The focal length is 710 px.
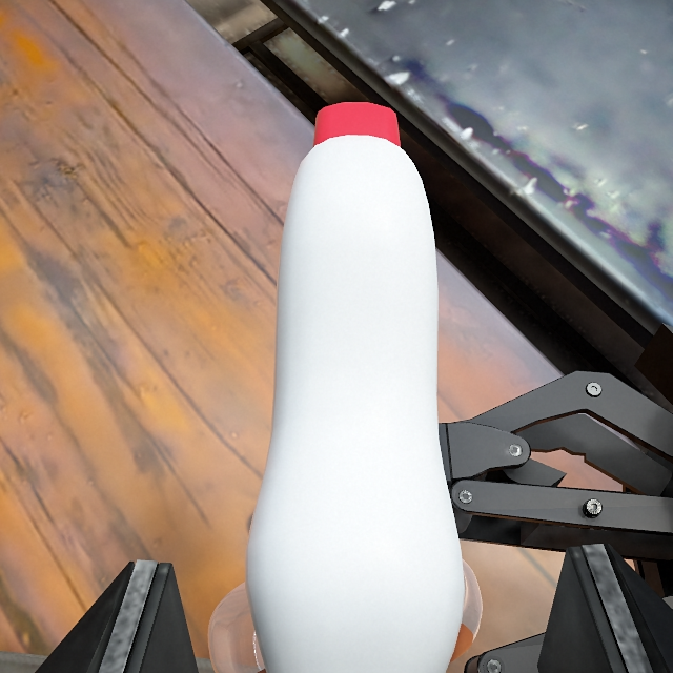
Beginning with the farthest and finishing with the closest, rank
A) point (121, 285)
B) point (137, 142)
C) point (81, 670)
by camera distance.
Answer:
point (137, 142) > point (121, 285) > point (81, 670)

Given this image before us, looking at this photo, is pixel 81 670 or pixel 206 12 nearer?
pixel 81 670

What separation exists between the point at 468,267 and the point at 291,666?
118.1 cm

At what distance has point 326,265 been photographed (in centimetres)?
10.4

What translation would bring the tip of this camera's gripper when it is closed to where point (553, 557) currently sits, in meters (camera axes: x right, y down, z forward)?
(0.095, 0.064, 0.225)

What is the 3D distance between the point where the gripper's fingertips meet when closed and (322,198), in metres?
0.059

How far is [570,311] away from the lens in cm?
120.4

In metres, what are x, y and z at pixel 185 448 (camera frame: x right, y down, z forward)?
(-0.074, 0.055, 0.351)

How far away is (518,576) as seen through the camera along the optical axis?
12.78 inches

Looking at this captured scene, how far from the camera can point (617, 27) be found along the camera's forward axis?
2.670 feet

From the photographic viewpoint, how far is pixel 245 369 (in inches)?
14.57

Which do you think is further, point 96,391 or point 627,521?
point 96,391

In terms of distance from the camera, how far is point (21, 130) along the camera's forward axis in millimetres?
441

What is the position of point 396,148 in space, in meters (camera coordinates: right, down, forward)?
(0.010, -0.030, 0.115)

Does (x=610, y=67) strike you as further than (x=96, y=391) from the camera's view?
Yes

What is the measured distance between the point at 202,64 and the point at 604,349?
35.56 inches

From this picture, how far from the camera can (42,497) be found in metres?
0.340

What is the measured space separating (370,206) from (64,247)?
1.117ft

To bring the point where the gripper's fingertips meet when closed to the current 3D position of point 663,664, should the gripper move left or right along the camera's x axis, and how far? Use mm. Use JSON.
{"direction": "right", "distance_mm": 31}

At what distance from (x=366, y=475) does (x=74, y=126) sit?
1.345 ft

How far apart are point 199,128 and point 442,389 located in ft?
0.730

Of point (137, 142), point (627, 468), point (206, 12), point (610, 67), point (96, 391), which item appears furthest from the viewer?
point (206, 12)

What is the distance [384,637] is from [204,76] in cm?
43.3

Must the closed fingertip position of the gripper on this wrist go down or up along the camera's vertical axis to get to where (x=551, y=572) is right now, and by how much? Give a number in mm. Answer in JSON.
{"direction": "down", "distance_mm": 69}

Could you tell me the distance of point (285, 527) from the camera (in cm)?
9.7

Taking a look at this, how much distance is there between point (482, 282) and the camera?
1.229m

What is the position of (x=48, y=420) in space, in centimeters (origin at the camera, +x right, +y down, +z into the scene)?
(-14.4, 4.2, 35.8)
